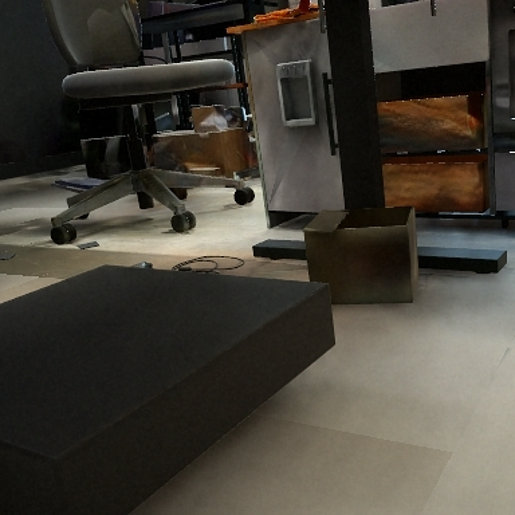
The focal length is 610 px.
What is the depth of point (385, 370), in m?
0.870
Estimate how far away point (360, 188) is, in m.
1.310
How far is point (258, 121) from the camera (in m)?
1.744
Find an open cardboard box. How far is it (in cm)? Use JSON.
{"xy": [348, 244], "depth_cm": 110.7}
